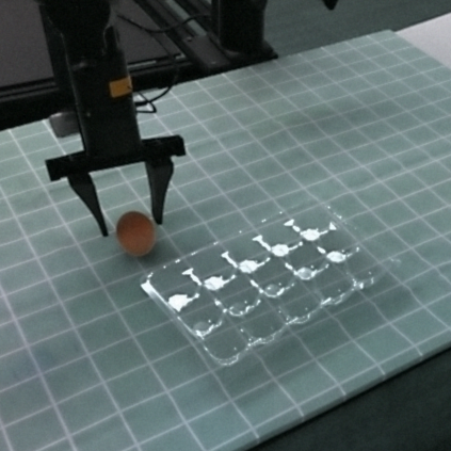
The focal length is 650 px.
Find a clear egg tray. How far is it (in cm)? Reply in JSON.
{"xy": [263, 294], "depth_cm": 65.9}
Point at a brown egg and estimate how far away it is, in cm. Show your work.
Location: (133, 232)
Edges: (135, 211), (135, 255)
Size in the image = 255 - 211 = 44 px
True size ≈ 5.0 cm
Depth = focal length × true size / size in the image = 650 × 5.0 / 44 = 73.9 cm
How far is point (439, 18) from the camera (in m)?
1.200
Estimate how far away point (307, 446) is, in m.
1.426
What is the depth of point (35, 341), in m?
0.644
